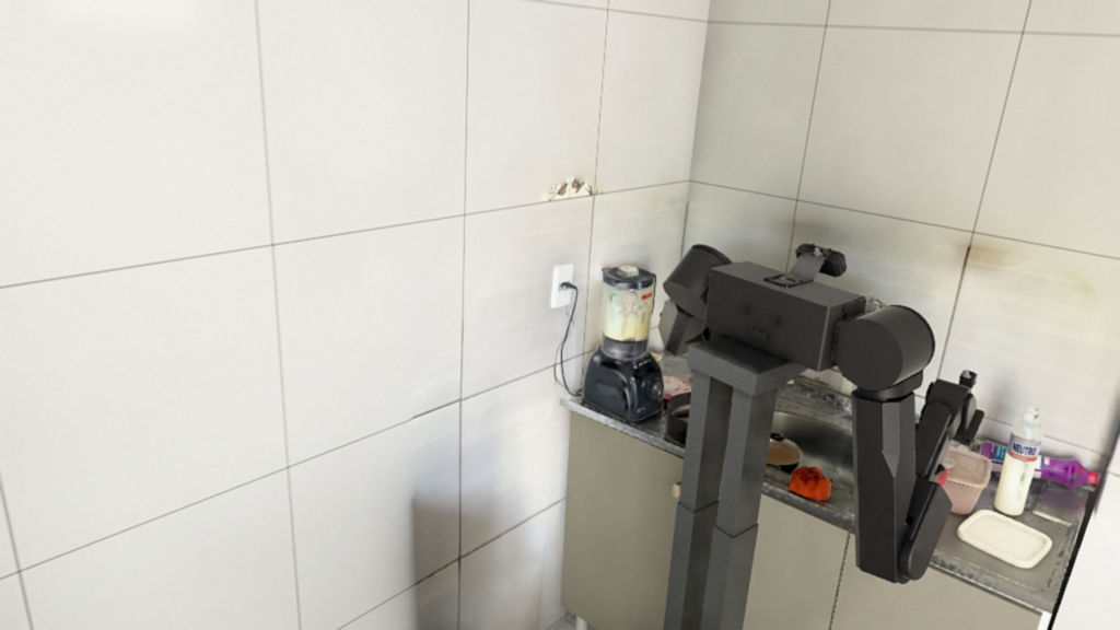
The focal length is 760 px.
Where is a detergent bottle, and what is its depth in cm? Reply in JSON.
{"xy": [1014, 483], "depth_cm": 166.3}
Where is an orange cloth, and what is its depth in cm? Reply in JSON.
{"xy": [808, 482], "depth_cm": 169.7}
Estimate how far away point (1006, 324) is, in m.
1.84
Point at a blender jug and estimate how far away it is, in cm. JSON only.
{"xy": [620, 341], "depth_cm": 198.7}
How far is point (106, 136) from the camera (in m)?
1.12
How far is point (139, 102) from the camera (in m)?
1.14
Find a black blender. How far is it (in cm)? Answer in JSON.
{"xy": [628, 387], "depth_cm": 199.1}
